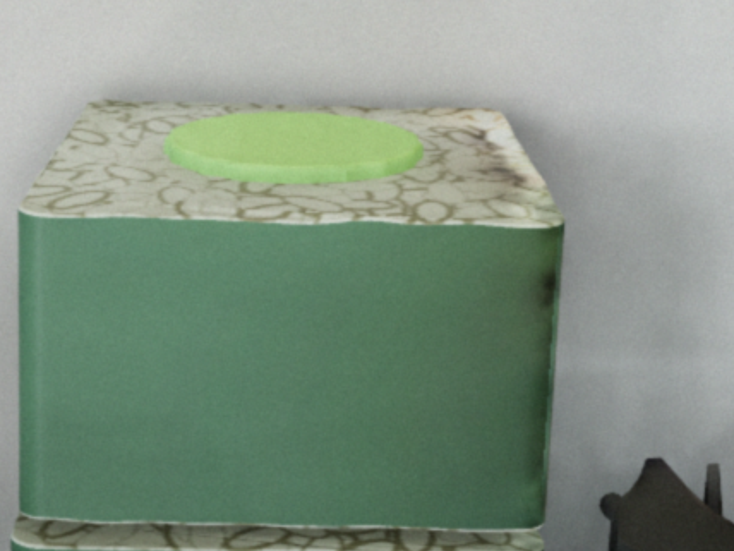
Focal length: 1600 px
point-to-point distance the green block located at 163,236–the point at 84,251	0.005 m.
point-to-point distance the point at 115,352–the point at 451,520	0.025 m.
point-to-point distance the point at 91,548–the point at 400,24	0.053 m.
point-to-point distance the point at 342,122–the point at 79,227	0.030 m.
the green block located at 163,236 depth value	0.101 m.
